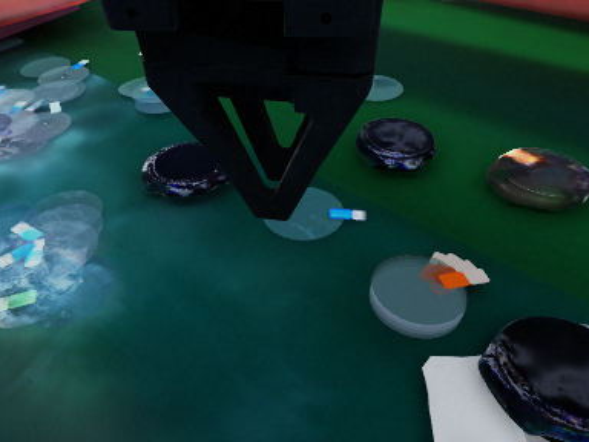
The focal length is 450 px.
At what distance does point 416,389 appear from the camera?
0.174m

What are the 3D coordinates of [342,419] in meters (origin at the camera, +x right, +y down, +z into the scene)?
(0.017, 0.071, 0.165)

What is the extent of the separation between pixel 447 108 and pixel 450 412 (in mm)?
234

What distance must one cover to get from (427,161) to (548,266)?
3.67 inches

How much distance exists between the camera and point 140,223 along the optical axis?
242 millimetres

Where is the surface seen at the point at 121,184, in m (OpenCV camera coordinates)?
(-0.105, -0.022, 0.267)

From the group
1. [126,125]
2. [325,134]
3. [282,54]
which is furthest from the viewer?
[126,125]

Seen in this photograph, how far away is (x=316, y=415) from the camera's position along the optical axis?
166 mm

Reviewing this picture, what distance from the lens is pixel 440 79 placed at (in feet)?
1.218

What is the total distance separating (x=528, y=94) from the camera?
0.350m

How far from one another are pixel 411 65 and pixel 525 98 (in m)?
0.093

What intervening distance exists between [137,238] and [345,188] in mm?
121

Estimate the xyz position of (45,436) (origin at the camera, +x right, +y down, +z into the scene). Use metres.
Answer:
(-0.090, 0.078, 0.157)

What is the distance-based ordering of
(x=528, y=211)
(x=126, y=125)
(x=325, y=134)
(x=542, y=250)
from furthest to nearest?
(x=126, y=125), (x=528, y=211), (x=542, y=250), (x=325, y=134)

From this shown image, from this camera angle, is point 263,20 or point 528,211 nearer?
point 263,20

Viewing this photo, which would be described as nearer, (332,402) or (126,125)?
(332,402)

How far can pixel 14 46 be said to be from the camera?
0.437 m

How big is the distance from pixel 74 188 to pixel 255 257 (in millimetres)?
127

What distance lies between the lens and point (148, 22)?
0.104m

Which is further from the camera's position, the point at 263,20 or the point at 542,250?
the point at 542,250

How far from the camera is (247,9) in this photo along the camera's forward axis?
16.4 centimetres

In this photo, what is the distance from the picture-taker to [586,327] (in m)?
0.182
